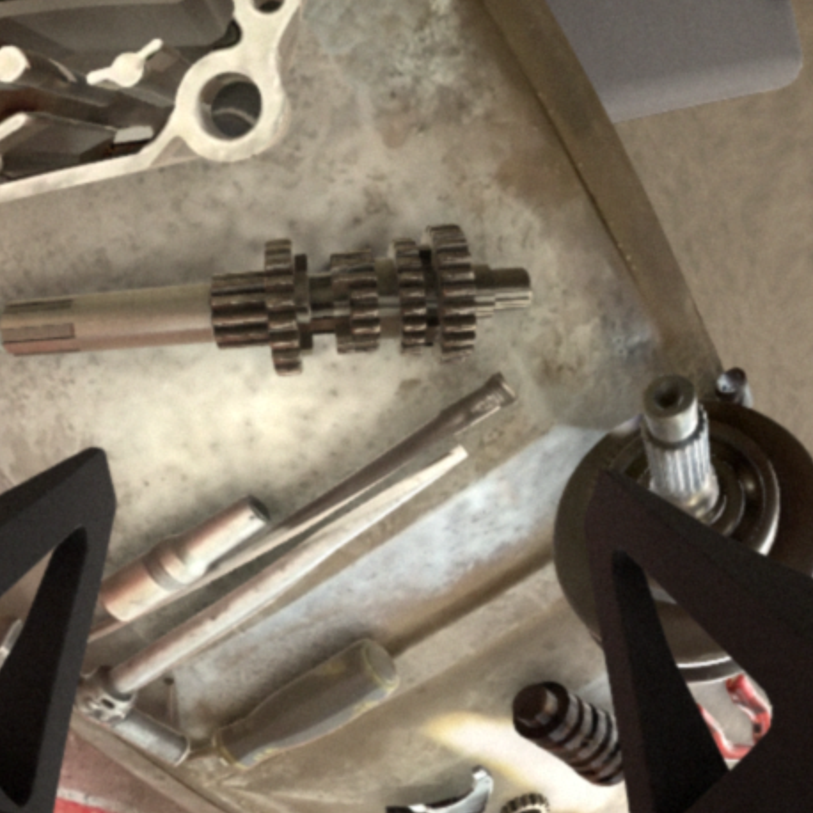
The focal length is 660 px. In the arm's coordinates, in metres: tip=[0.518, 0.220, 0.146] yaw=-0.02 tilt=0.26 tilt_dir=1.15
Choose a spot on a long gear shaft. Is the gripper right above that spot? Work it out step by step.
Long gear shaft: pixel (412, 304)
Going straight down, the gripper lands at: (319, 325)
Offset right in the image ≈ 0.029 m
Offset up in the image ≈ 0.011 m
Image right, in the arm's axes = (cos(yaw), sin(yaw)) = (cos(-0.02), sin(-0.02)) = (1.000, -0.020)
Image up, in the arm's axes = (-sin(yaw), cos(yaw)) = (0.020, 1.000)
Move = offset right × image right + offset up × image up = 0.029 × (1.000, -0.020) + 0.011 × (0.020, 1.000) = (0.029, 0.010) m
Goal = tip + move = (0.518, 0.220) + (0.029, 0.010) = (0.547, 0.230) m
Length of the move = √(0.029² + 0.010²) = 0.031 m
Lined up (within 0.02 m)? 0.031 ≥ 0.02, so no
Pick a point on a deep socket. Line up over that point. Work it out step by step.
Deep socket: pixel (213, 538)
Going straight down, the gripper lands at: (319, 325)
Offset right in the image ≈ -0.041 m
Offset up in the image ≈ -0.094 m
Image right, in the arm's axes = (cos(yaw), sin(yaw)) = (cos(-0.02), sin(-0.02)) = (1.000, -0.020)
Image up, in the arm's axes = (-sin(yaw), cos(yaw)) = (0.020, 1.000)
Move = offset right × image right + offset up × image up = -0.041 × (1.000, -0.020) + (-0.094) × (0.020, 1.000) = (-0.043, -0.093) m
Goal = tip + move = (0.518, 0.220) + (-0.043, -0.093) = (0.475, 0.127) m
Length of the move = √((-0.043)² + (-0.093)²) = 0.102 m
Lined up already (within 0.02 m)? 0.102 ≥ 0.02, so no
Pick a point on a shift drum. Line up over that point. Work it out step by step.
Shift drum: pixel (597, 762)
Going straight down, the gripper lands at: (319, 325)
Offset right in the image ≈ 0.160 m
Offset up in the image ≈ -0.258 m
Image right, in the arm's axes = (cos(yaw), sin(yaw)) = (cos(-0.02), sin(-0.02)) = (1.000, -0.020)
Image up, in the arm's axes = (-sin(yaw), cos(yaw)) = (0.020, 1.000)
Move = offset right × image right + offset up × image up = 0.160 × (1.000, -0.020) + (-0.258) × (0.020, 1.000) = (0.155, -0.261) m
Goal = tip + move = (0.518, 0.220) + (0.155, -0.261) = (0.673, -0.041) m
Length of the move = √(0.155² + (-0.261)²) = 0.304 m
Lined up already (within 0.02 m)? 0.304 ≥ 0.02, so no
